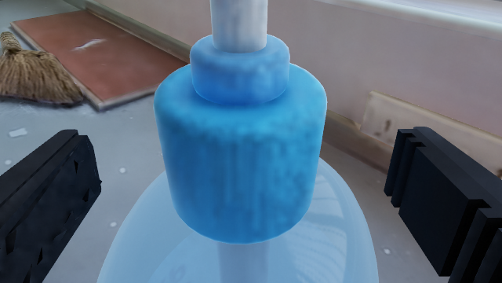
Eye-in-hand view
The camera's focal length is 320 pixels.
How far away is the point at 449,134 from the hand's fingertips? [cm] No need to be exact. 32 cm
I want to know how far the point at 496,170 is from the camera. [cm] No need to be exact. 31 cm
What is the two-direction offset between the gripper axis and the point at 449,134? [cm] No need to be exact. 21 cm right, 10 cm down
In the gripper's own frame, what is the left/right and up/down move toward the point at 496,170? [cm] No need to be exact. 24 cm right, 13 cm down
